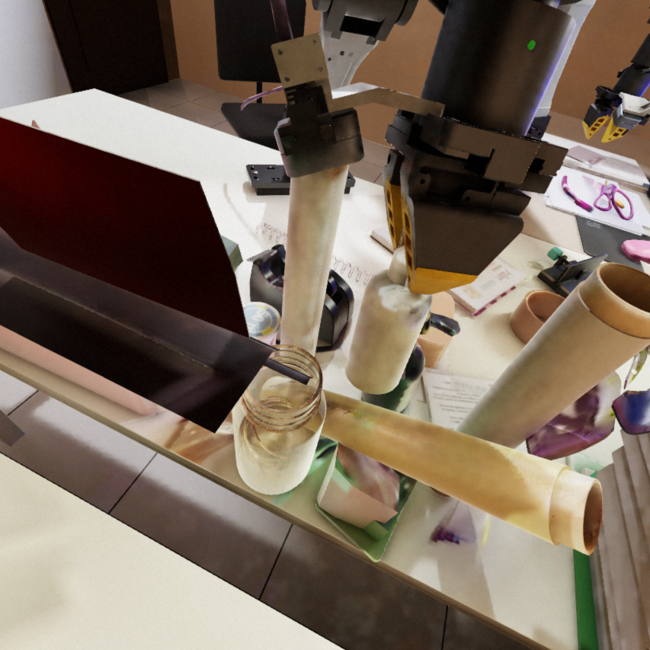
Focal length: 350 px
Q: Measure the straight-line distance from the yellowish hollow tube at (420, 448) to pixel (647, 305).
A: I'd say 13.7 cm.
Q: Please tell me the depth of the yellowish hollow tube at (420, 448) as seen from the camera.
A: Depth: 20.5 cm.
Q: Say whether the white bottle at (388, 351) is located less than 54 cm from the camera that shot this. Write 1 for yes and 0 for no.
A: 1
